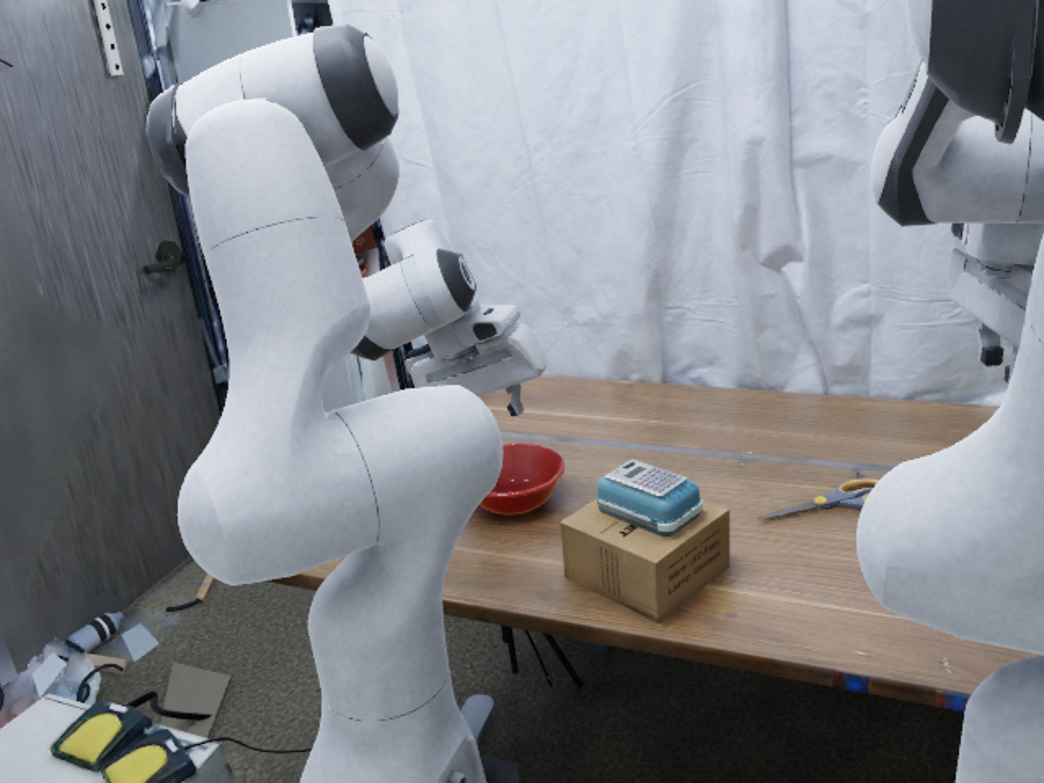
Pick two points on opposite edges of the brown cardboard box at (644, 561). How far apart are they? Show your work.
True size ≈ 20.9 cm
Edges: (563, 561), (729, 561)
Apparent size = 729 − 563 = 166 px
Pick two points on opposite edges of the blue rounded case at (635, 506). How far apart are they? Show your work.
True size ≈ 12.8 cm
Edges: (597, 505), (701, 509)
Apparent size = √((701 − 597)² + (509 − 505)²) = 104 px
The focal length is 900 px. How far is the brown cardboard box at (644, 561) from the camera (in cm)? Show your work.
Distance from the camera = focal length × true size / apparent size = 900 × 20.9 / 166 = 113.3 cm
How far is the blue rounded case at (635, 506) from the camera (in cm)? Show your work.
Distance from the camera = focal length × true size / apparent size = 900 × 12.8 / 104 = 110.8 cm
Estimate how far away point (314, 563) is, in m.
0.665
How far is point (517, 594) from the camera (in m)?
1.143
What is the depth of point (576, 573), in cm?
114.5
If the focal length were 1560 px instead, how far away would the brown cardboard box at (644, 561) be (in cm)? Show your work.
Distance from the camera = focal length × true size / apparent size = 1560 × 20.9 / 166 = 196.4 cm
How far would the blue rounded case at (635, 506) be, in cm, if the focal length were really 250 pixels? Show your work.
Distance from the camera = focal length × true size / apparent size = 250 × 12.8 / 104 = 30.8 cm
